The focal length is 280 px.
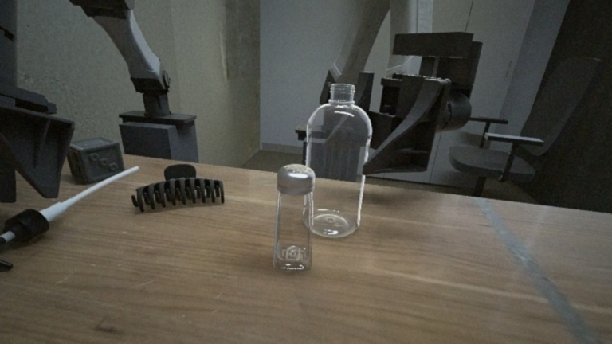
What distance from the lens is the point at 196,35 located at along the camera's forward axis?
1.79 meters

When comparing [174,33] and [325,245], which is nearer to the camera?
[325,245]

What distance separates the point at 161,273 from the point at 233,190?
178 millimetres

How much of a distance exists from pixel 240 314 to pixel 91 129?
4.205 ft

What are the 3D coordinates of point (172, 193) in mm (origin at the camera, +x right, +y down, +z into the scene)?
(-172, 27, 363)

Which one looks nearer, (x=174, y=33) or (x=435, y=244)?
(x=435, y=244)

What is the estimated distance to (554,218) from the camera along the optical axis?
39.7 cm

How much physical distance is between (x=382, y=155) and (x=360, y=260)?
0.11 m

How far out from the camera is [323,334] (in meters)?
0.21

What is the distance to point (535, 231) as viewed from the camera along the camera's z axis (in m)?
0.36

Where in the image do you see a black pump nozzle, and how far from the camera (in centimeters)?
[37, 223], 29.0 centimeters

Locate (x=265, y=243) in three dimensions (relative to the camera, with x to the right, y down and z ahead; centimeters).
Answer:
(-4.5, 7.9, 31.3)

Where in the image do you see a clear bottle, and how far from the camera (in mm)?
(334, 154), 285 mm

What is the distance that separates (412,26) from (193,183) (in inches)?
15.40

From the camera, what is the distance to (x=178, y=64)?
1.65m

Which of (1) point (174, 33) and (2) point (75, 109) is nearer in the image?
(2) point (75, 109)

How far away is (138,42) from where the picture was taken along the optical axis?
60.5 cm

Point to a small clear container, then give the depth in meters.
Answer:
(292, 249), 0.264 meters

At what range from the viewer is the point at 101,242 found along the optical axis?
0.983 feet

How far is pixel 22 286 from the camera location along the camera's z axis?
0.24 m

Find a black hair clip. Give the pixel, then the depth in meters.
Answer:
(174, 181), 0.383 meters
